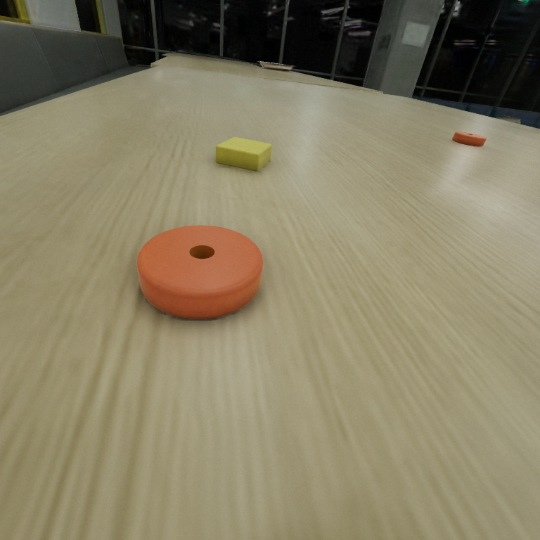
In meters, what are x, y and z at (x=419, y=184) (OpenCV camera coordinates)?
(0.106, -0.060, 0.207)

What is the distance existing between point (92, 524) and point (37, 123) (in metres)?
0.269

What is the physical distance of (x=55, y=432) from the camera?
0.176 feet

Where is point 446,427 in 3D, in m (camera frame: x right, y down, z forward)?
(0.038, 0.034, 0.063)

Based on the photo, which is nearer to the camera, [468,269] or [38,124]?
[468,269]

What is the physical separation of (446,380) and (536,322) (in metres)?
0.051

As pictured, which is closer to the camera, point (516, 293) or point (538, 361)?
point (538, 361)

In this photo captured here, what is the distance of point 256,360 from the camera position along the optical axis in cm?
7.2

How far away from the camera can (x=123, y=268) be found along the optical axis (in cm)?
9.4

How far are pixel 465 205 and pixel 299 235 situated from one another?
126 mm

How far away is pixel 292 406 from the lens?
0.063 metres

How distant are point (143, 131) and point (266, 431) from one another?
25.0cm

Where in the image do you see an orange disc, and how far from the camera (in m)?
(184,270), 0.080 m

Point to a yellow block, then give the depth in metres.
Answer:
(253, 157), 0.182 metres

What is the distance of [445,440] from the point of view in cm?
6.1

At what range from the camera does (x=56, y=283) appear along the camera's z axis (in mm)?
85

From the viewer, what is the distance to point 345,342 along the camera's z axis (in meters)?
0.080

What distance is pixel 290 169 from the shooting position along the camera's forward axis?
200 millimetres
